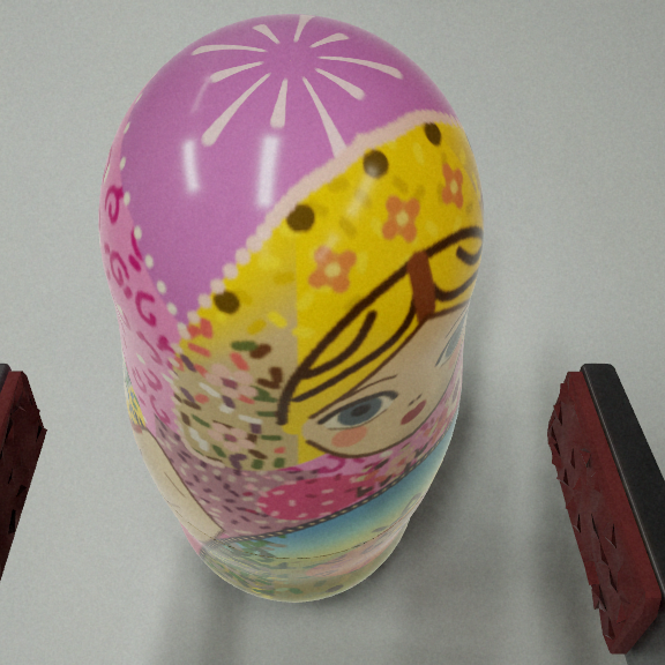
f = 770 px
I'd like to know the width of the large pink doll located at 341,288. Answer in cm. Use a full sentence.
A gripper closing on the large pink doll located at 341,288 needs an opening of about 5.7 centimetres.
